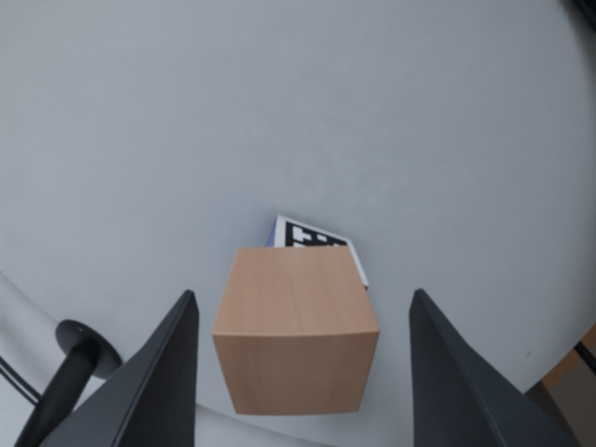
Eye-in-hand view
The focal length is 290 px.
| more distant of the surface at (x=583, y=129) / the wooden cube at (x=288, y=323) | the surface at (x=583, y=129) |
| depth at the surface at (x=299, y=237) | 13 centimeters |
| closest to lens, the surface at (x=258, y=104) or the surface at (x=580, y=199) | the surface at (x=258, y=104) |
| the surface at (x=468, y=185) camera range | 14 centimeters |
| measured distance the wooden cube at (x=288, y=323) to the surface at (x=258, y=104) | 10 centimeters |
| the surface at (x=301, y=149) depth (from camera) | 13 centimeters |
